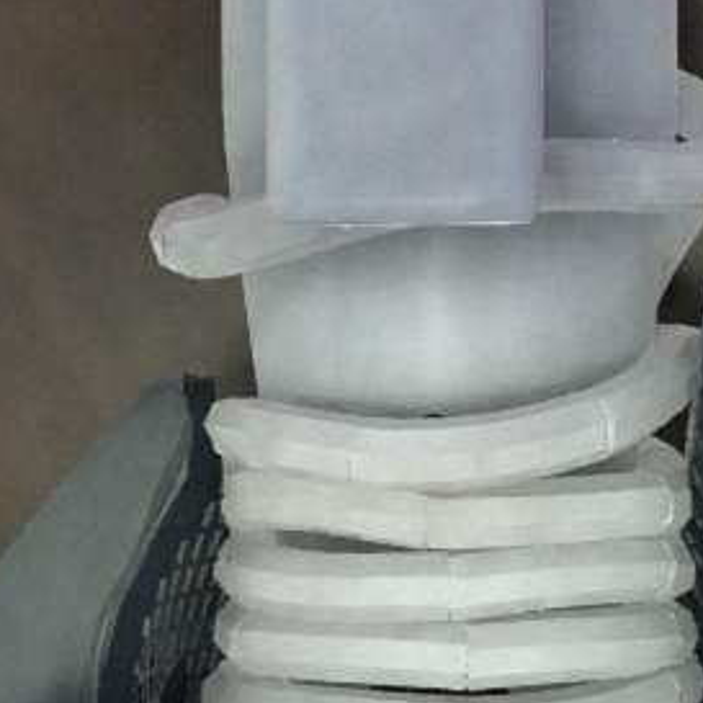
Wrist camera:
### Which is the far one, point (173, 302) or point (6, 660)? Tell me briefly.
Point (173, 302) is the more distant one.

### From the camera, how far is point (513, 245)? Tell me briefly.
Roughly 10.5 cm.

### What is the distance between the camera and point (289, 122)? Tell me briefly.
That's 9.0 cm.

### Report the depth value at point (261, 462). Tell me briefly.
About 10.6 cm.

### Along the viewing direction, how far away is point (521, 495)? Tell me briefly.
The camera is 10.1 cm from point (521, 495).

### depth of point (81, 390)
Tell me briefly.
Its depth is about 16.7 cm.

